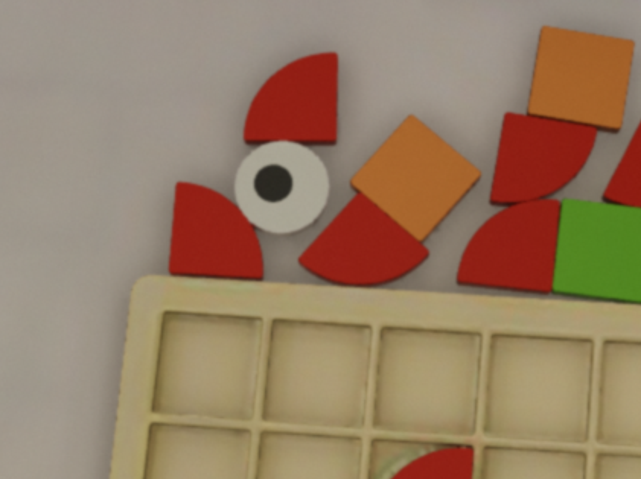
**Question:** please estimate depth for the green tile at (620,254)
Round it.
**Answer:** 19 in

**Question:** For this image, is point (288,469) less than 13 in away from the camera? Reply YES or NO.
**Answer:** NO

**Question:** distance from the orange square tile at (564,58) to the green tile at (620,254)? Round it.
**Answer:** 2 in

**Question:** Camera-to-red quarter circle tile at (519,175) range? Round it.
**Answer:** 20 in

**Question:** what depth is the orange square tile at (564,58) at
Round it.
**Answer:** 20 in

